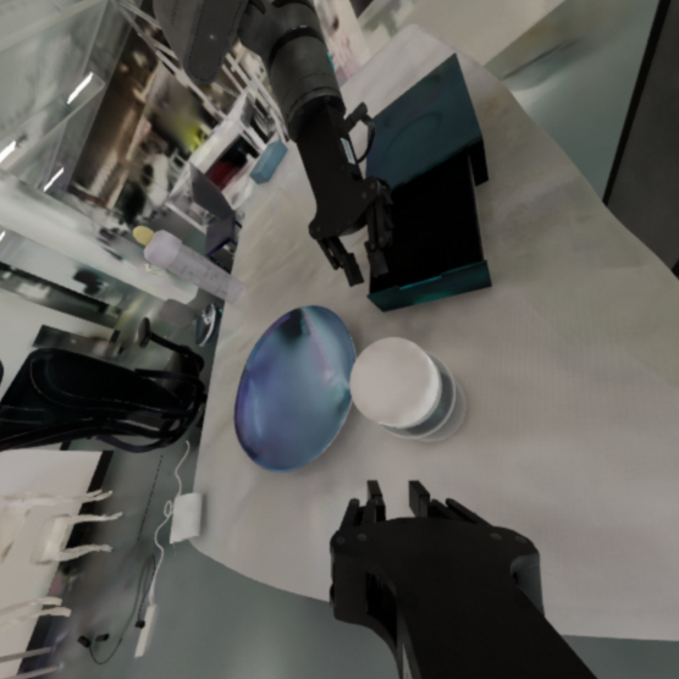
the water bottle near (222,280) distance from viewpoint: 583 mm.
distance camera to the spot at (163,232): 493 mm.
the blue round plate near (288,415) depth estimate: 365 mm.
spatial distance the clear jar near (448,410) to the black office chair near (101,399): 1448 mm.
